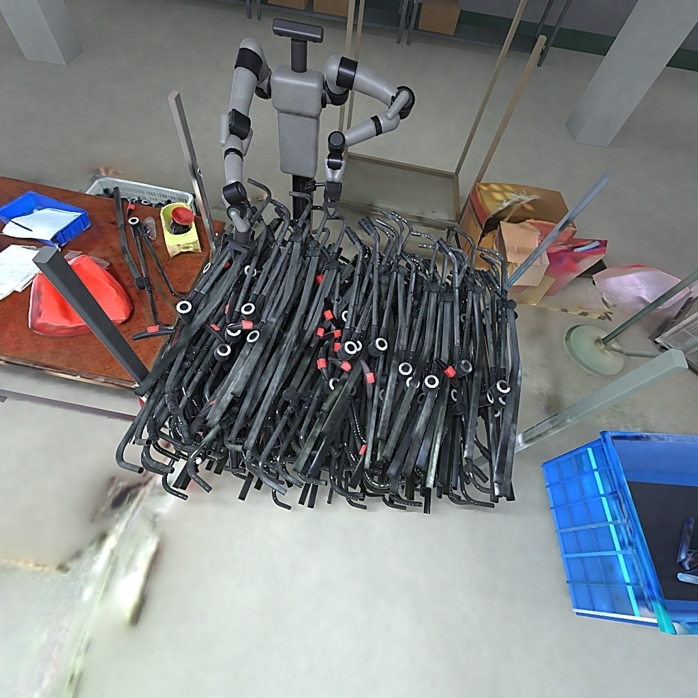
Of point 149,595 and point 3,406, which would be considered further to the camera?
point 3,406

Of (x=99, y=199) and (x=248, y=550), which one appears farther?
(x=99, y=199)

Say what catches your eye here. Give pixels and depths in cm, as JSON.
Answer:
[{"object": "grey metal post", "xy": [176, 105], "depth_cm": 105.4}]

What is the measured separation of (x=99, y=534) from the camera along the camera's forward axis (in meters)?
1.644

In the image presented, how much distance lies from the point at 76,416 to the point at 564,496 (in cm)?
253.2

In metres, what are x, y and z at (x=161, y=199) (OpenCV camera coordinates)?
(-1.251, -0.997, 2.396)

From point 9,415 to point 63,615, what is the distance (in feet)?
3.385

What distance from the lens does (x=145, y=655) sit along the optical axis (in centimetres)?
144.7

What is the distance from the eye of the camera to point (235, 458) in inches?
47.38

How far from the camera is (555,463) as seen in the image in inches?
73.92

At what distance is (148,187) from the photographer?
91.76 inches

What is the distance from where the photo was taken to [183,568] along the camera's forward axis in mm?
1612

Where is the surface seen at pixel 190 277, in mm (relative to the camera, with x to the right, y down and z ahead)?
(-756, -343, 1715)

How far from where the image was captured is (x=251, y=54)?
1253 millimetres

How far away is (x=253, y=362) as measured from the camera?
3.633ft

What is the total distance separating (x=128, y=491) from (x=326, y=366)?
1256 mm

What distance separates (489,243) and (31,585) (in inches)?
119.33

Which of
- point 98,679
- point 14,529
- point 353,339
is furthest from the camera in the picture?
point 14,529
